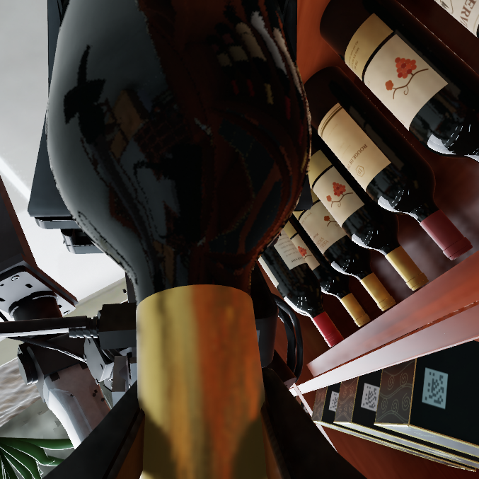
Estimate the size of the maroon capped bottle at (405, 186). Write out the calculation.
Physical size ≈ 28.9 cm
Edges: (307, 80), (466, 252)
Size in pixels = √((466 - 307)² + (252 - 80)²) = 234 px
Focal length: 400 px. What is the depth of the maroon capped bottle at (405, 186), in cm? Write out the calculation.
Distance = focal length × physical size / size in pixels = 400 × 28.9 / 234 = 49.4 cm
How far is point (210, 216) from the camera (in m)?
0.084
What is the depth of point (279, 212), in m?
0.097
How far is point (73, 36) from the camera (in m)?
0.096
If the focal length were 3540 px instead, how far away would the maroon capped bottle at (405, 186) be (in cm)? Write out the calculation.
Distance = focal length × physical size / size in pixels = 3540 × 28.9 / 234 = 437.2 cm
